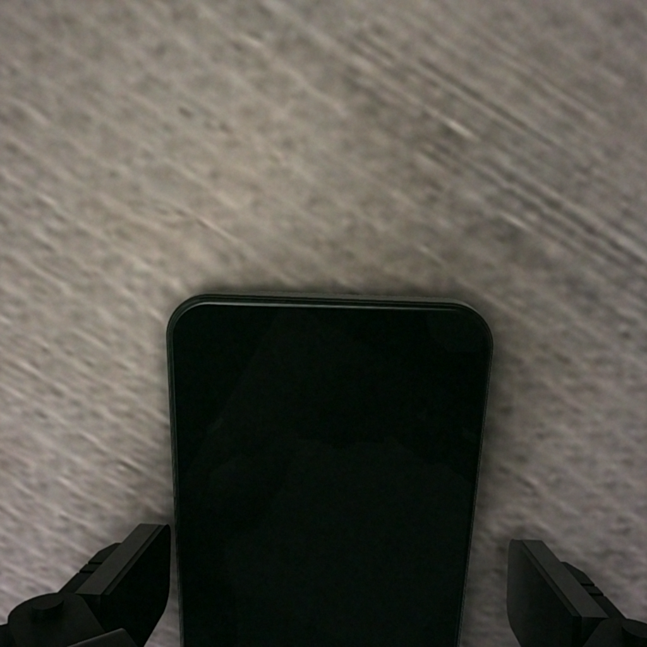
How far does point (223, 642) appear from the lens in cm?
14.6

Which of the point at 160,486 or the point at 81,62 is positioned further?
the point at 160,486

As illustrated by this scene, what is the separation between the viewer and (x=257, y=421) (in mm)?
130

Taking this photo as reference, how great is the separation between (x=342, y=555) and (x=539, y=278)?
3.30 inches

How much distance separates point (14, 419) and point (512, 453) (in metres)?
0.130

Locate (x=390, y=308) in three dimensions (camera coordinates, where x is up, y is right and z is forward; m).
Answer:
(0.003, 0.015, 0.121)

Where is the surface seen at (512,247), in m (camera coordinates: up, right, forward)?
(0.018, 0.044, 0.128)

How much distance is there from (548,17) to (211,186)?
8.2cm

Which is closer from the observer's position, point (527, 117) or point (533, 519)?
point (527, 117)

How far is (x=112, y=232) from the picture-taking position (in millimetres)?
130

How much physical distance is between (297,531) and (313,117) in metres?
0.099

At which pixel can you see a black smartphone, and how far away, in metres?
(362,457), 0.131 metres

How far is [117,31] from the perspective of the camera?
12.0 centimetres

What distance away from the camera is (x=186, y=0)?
0.118 m

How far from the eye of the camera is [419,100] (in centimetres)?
12.0

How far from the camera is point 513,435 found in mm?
139

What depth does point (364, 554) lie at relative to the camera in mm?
138
